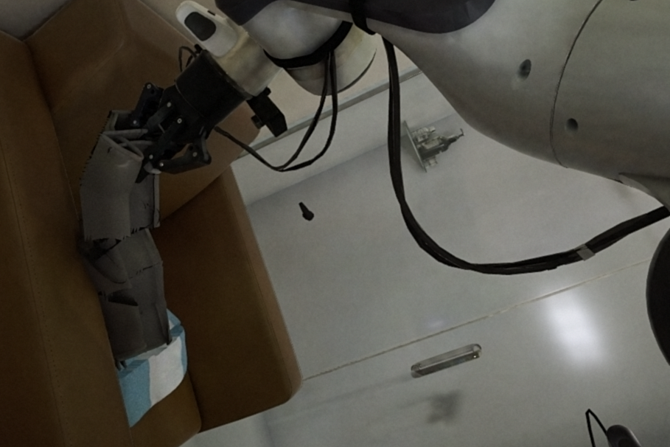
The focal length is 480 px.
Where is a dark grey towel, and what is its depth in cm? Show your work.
Position in the image: (122, 279)
Opposite edges: (77, 242), (152, 238)
Size in the image = √((152 - 77)² + (242 - 238)²) = 75 px
Real size ≈ 10.4 cm
Depth = focal length × real size / size in the image = 480 × 10.4 / 75 = 66.6 cm
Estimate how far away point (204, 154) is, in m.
0.550
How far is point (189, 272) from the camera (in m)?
1.221
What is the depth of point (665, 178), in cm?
24.3
